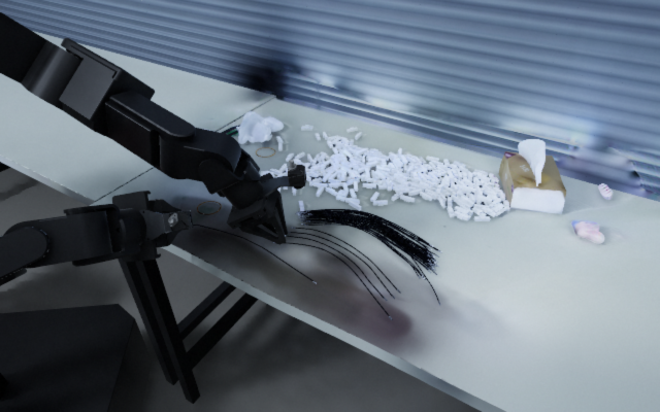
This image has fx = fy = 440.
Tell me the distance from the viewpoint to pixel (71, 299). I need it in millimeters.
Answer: 1605 mm
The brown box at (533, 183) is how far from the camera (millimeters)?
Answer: 823 mm
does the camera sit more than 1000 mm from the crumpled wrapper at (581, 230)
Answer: No
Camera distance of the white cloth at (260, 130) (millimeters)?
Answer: 1033 mm
